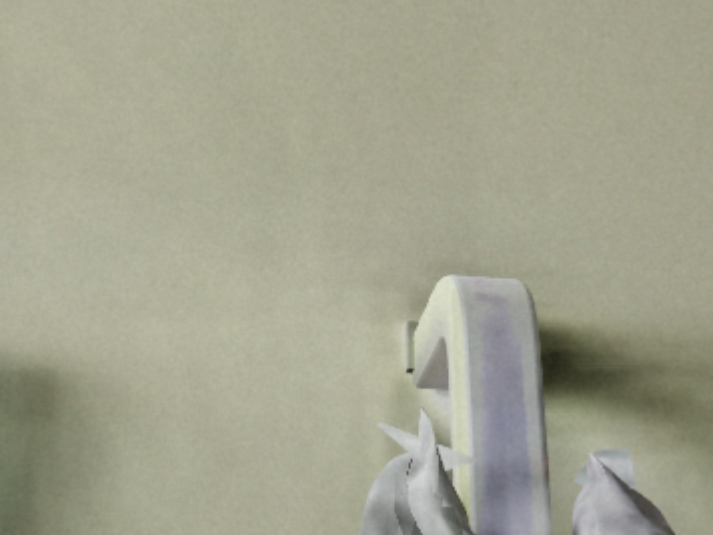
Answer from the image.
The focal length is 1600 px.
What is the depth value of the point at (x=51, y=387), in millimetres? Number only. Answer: 204
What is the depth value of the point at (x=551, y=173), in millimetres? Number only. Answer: 232
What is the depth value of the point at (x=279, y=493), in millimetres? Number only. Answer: 201
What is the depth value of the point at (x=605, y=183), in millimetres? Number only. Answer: 232
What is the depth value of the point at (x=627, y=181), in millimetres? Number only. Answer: 233
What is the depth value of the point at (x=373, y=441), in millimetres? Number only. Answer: 207
